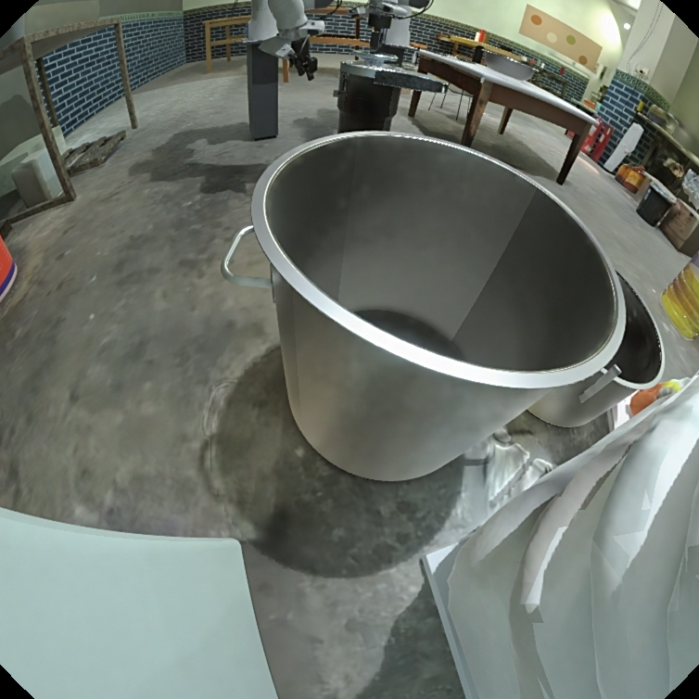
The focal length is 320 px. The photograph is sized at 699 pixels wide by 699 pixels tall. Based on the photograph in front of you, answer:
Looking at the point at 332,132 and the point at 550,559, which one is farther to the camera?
the point at 332,132

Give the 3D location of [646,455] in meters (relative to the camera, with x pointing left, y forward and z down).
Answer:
(-0.246, 0.176, 0.087)

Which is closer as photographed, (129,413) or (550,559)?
(550,559)

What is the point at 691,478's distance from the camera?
0.132 meters

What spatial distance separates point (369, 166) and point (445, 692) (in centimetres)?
87.6

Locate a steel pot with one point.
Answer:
[374, 231]

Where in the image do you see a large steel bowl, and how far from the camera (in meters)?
(518,70), 1.117 meters

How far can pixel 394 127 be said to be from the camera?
4.901 ft

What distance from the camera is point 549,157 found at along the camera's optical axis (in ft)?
5.758

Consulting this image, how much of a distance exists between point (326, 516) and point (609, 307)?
1.641ft

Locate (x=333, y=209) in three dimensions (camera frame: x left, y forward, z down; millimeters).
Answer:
(24, 455, -211)

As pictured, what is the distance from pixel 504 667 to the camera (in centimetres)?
21.0

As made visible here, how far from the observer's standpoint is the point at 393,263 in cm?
61.3

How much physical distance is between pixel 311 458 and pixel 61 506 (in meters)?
0.533

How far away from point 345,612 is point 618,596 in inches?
16.92

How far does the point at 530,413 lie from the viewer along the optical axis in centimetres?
62.7

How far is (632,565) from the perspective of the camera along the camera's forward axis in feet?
0.384

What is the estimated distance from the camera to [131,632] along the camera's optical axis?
0.095 metres

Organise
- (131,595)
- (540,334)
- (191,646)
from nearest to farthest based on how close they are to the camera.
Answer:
(131,595)
(191,646)
(540,334)
